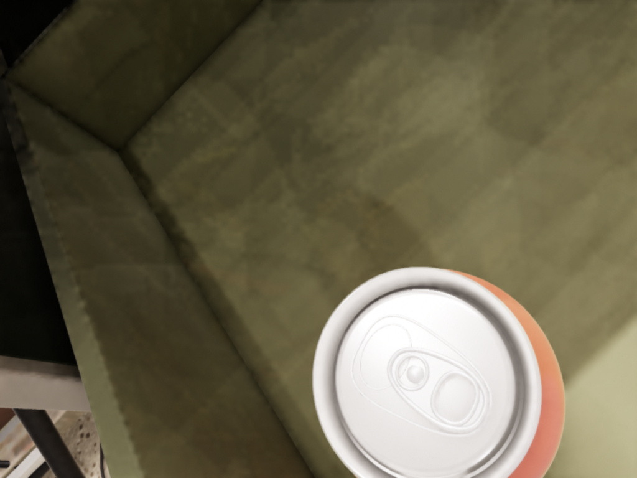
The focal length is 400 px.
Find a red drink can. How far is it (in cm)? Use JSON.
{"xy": [467, 412], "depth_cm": 9.2}
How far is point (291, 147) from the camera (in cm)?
31.3
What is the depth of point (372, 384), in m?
0.104
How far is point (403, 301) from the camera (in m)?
0.109
